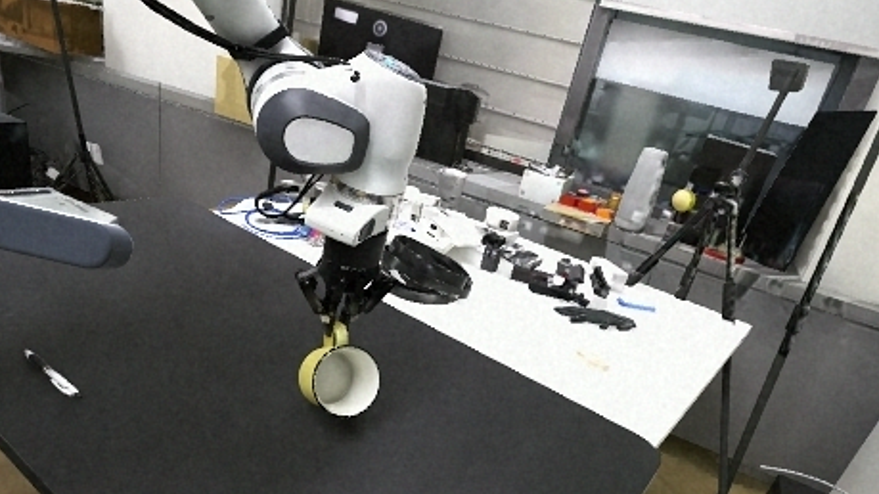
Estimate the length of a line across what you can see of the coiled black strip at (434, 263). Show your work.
Physical span: about 19.3 cm
Opposite edges: (390, 242), (467, 280)
Span in the image = sqrt((467 - 390)^2 + (280 - 242)^2) = 86 px
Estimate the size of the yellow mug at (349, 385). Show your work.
Physical span: about 10.8 cm
Opposite edges: (314, 350), (369, 405)
Span in the image = sqrt((369 - 314)^2 + (405 - 350)^2) = 78 px
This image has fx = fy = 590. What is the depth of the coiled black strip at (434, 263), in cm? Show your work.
Distance from the camera = focal length * physical span / span in the image = 590 * 19.3 / 86 = 132.4 cm
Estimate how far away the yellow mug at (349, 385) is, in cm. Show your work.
Distance from the camera = focal length * physical span / span in the image = 590 * 10.8 / 78 = 81.7 cm
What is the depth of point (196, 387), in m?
0.829
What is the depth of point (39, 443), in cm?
67.7
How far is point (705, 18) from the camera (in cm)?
203.1
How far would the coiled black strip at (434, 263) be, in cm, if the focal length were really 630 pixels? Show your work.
Distance from the camera = focal length * physical span / span in the image = 630 * 19.3 / 86 = 141.4 cm
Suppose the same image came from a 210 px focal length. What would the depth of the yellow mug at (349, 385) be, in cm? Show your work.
Distance from the camera = focal length * physical span / span in the image = 210 * 10.8 / 78 = 29.1 cm
